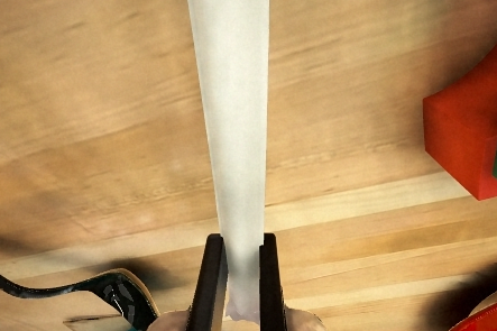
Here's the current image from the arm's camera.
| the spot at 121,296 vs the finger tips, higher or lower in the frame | Lower. |
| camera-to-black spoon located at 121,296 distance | 0.197 meters. |
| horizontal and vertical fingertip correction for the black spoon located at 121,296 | 0.108 meters left; 0.125 meters down. |
